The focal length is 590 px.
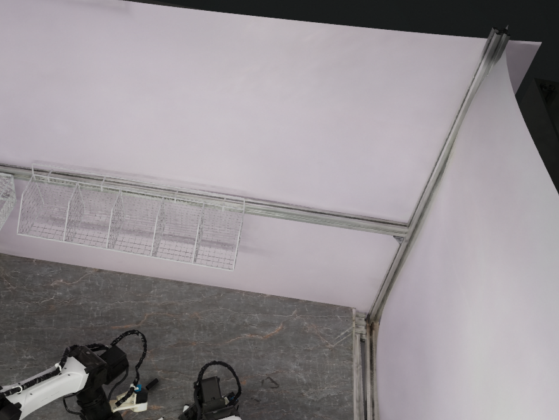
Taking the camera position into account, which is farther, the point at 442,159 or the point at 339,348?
the point at 339,348

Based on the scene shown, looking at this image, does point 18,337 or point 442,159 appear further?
point 18,337

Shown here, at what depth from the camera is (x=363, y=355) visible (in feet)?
6.011

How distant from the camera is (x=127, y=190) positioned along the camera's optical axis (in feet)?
4.989

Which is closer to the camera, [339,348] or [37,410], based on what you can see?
[37,410]

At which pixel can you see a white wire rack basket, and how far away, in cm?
(200, 223), 153.5 cm

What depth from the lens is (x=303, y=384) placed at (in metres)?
1.644

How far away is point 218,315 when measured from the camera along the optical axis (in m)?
1.757

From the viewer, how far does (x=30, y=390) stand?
1120 millimetres

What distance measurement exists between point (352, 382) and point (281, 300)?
1.084ft

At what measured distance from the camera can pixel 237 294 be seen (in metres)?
1.820

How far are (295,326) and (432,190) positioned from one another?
0.607 meters

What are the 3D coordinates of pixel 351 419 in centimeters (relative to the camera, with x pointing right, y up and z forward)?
(19.3, -56.5, 159.1)

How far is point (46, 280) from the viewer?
1760 mm

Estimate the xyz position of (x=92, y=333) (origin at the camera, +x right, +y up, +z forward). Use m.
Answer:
(-0.523, -0.346, 1.661)

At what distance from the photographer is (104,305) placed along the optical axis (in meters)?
1.728

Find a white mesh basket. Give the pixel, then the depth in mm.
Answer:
[11,200], 1587 mm

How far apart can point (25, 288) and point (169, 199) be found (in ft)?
1.828

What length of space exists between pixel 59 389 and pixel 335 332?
851 mm
